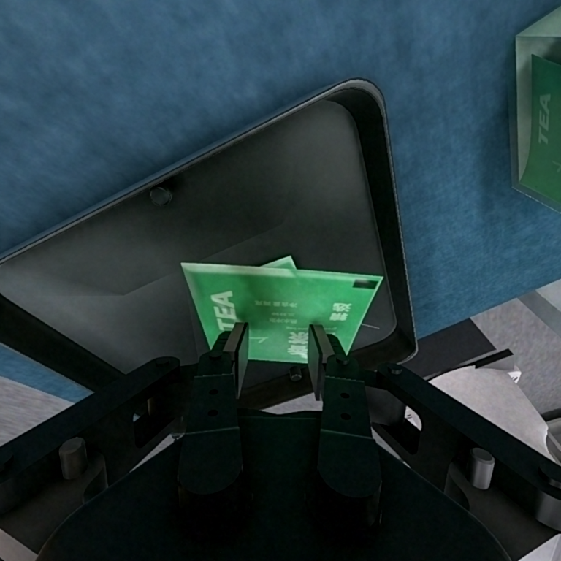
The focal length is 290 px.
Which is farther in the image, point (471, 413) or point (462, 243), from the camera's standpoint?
point (462, 243)

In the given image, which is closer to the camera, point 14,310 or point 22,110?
point 22,110

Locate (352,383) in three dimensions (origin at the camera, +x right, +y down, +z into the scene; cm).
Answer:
(2.2, 3.2, 8.7)

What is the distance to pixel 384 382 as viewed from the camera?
102 millimetres

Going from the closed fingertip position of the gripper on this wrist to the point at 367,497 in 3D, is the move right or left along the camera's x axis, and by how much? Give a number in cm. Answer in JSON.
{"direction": "right", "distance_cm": 1.6}

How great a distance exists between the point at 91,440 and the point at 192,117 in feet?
0.545

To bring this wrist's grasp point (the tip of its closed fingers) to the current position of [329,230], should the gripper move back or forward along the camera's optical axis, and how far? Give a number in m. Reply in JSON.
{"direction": "forward", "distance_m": 0.074}

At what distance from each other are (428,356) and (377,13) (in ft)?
1.376

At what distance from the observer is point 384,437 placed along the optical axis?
104 millimetres

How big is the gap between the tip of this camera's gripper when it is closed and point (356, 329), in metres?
0.045

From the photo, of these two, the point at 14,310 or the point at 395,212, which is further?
the point at 14,310

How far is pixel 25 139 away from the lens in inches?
6.47

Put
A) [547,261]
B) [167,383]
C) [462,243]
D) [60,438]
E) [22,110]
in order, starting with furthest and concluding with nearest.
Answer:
1. [547,261]
2. [462,243]
3. [22,110]
4. [167,383]
5. [60,438]

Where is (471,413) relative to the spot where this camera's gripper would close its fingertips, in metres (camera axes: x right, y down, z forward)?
(0.057, 0.005, -0.068)

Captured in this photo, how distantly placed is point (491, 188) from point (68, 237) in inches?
12.43

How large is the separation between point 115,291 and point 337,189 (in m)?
0.196

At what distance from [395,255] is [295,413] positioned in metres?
0.169

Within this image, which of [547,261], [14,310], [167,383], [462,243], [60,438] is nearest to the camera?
[60,438]

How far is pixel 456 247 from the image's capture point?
26.1 cm

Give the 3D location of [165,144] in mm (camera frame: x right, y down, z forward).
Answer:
(-70, -83, 176)

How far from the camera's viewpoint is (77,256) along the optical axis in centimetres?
20.8

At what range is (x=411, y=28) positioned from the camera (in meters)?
0.155

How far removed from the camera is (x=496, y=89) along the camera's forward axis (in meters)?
0.180

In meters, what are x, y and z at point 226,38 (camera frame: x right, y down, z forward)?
(-0.028, -0.125, 0.147)

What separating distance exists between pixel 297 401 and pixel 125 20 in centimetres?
203.2

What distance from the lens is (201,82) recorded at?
0.158 m

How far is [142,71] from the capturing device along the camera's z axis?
0.152m
